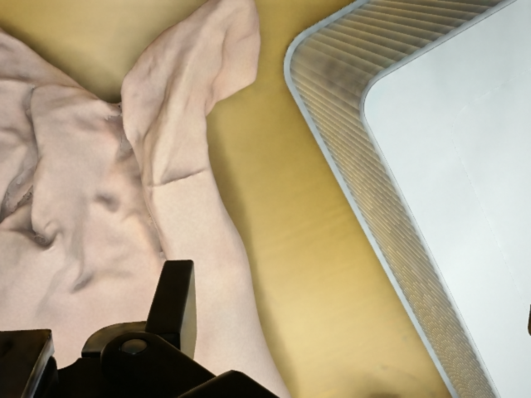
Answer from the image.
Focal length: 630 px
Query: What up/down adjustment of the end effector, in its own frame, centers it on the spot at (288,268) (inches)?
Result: 5.4in down
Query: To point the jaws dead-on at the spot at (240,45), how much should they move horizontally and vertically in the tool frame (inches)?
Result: 1.4in left, then 1.4in up
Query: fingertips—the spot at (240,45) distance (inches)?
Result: 10.5in
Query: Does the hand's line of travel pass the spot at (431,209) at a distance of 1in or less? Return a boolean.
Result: false
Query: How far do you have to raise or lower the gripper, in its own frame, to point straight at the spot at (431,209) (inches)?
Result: 1.3in down
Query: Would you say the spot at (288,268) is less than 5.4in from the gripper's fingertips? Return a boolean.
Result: false
